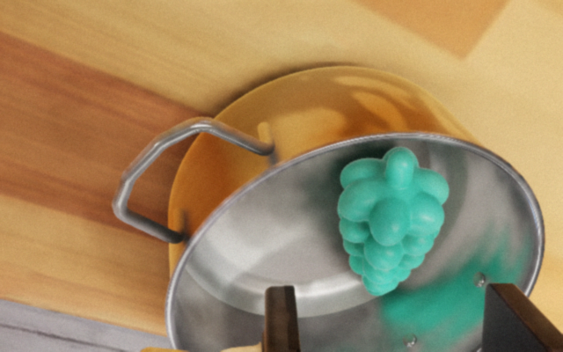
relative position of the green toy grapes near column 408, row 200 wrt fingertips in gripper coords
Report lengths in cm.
Head 1.9 centimeters right, 1.1 centimeters up and 6.4 centimeters forward.
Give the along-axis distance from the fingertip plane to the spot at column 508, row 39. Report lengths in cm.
Close to 9.1 centimeters.
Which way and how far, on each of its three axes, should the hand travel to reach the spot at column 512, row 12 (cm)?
Move the gripper 5.9 centimeters right, 7.5 centimeters up and 8.7 centimeters forward.
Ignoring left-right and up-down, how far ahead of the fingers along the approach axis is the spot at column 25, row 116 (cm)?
6.7 centimeters along the approach axis.
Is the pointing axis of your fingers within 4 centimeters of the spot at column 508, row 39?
No
